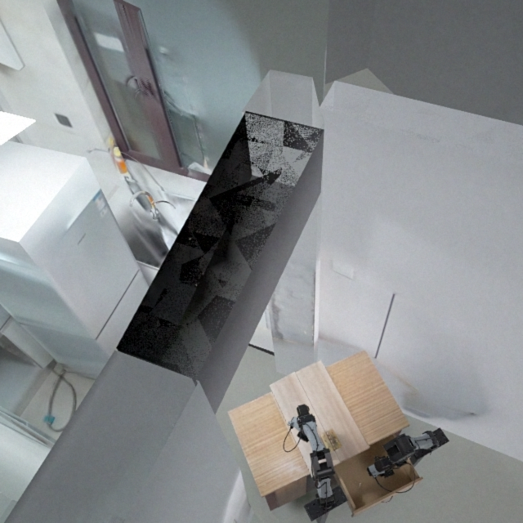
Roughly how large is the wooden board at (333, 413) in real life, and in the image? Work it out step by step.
True size: about 54.3 cm
Endpoints: (309, 364), (355, 455)
Apparent size = sqrt((355 - 309)^2 + (455 - 364)^2) = 102 px
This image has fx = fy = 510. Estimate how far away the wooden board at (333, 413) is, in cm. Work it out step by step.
Distance = focal length * true size / apparent size = 510 * 54.3 / 102 = 271.5 cm
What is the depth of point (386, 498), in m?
2.639
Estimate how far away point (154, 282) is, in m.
1.391
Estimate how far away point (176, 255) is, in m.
1.492
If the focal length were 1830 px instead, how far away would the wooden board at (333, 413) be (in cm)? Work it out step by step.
Distance = focal length * true size / apparent size = 1830 * 54.3 / 102 = 974.2 cm
